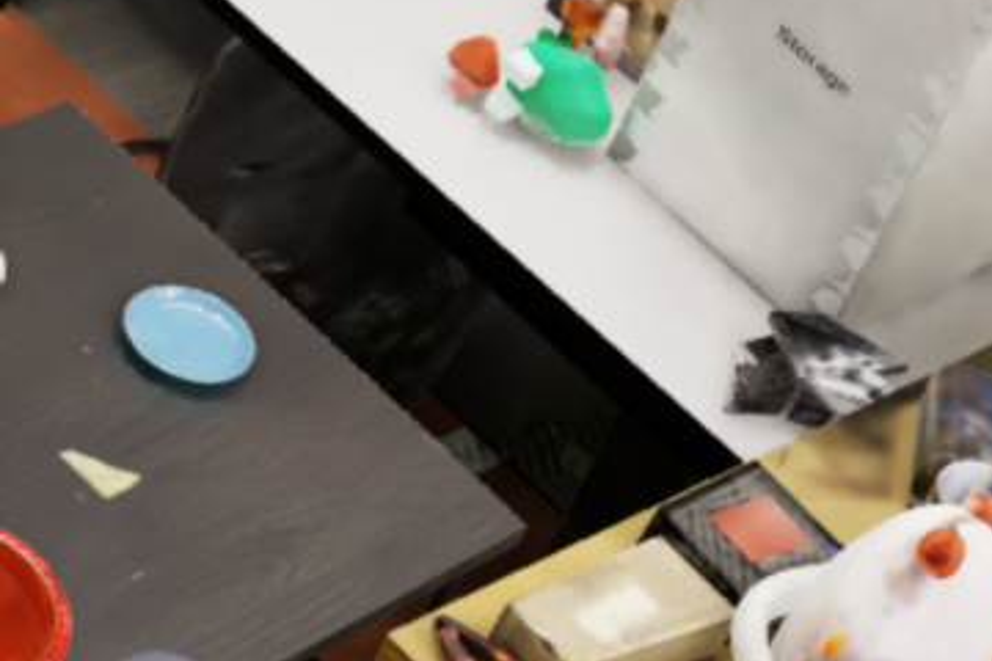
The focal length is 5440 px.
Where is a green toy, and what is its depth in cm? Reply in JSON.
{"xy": [585, 117], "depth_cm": 442.2}
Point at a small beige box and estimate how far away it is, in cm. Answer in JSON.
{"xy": [577, 623], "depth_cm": 378.4}
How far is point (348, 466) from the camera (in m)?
3.917
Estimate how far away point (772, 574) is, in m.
3.904
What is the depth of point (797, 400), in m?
4.304
